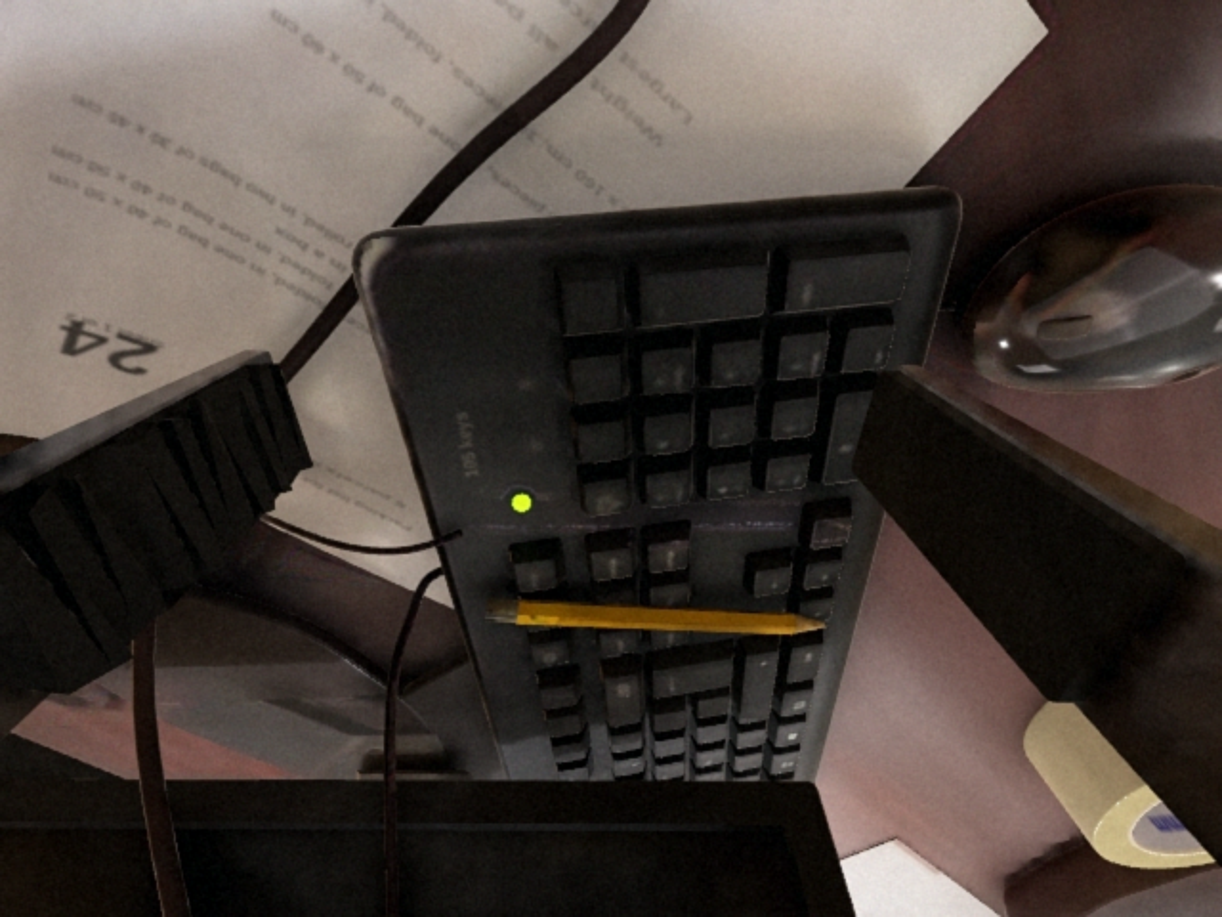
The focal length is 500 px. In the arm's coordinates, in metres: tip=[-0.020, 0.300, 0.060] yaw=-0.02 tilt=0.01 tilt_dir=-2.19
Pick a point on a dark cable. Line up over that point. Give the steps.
Dark cable: at (539, 104)
Where the gripper would land: (592, 333)
Gap right in the image ≈ -0.015 m
Gap up in the image ≈ 0.052 m
Image right, in the arm's axes = (cos(yaw), sin(yaw)) = (cos(-0.02), sin(-0.02)) = (1.000, -0.020)
Image up, in the arm's axes = (-sin(yaw), cos(yaw)) = (0.020, 1.000)
Move = gap right · image right + gap up · image up = -0.015 · (1.000, -0.020) + 0.052 · (0.020, 1.000) = (-0.014, 0.052) m
Target = tip + move = (-0.020, 0.300) + (-0.014, 0.052) = (-0.034, 0.352) m
Length of the move = √((-0.014)² + 0.052²) = 0.054 m
Lined up to begin with (within 0.02 m)? 0.054 ≥ 0.02, so no
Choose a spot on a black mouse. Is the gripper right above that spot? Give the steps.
Black mouse: at (1156, 279)
Where the gripper would land: (592, 333)
Gap right in the image ≈ 0.153 m
Gap up in the image ≈ 0.015 m
Image right, in the arm's axes = (cos(yaw), sin(yaw)) = (cos(-0.02), sin(-0.02)) = (1.000, -0.020)
Image up, in the arm's axes = (-sin(yaw), cos(yaw)) = (0.020, 1.000)
Move = gap right · image right + gap up · image up = 0.153 · (1.000, -0.020) + 0.015 · (0.020, 1.000) = (0.153, 0.012) m
Target = tip + move = (-0.020, 0.300) + (0.153, 0.012) = (0.133, 0.312) m
Length of the move = √(0.153² + 0.012²) = 0.153 m
Lined up (within 0.02 m)? 0.153 ≥ 0.02, so no
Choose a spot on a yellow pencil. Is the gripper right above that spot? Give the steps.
Yellow pencil: at (541, 612)
Where the gripper would land: (592, 333)
Gap right in the image ≈ -0.015 m
Gap up in the image ≈ -0.088 m
Image right, in the arm's axes = (cos(yaw), sin(yaw)) = (cos(-0.02), sin(-0.02)) = (1.000, -0.020)
Image up, in the arm's axes = (-sin(yaw), cos(yaw)) = (0.020, 1.000)
Move = gap right · image right + gap up · image up = -0.015 · (1.000, -0.020) + (-0.088) · (0.020, 1.000) = (-0.017, -0.088) m
Target = tip + move = (-0.020, 0.300) + (-0.017, -0.088) = (-0.037, 0.212) m
Length of the move = √((-0.017)² + (-0.088)²) = 0.090 m
Lined up (within 0.02 m)? 0.090 ≥ 0.02, so no
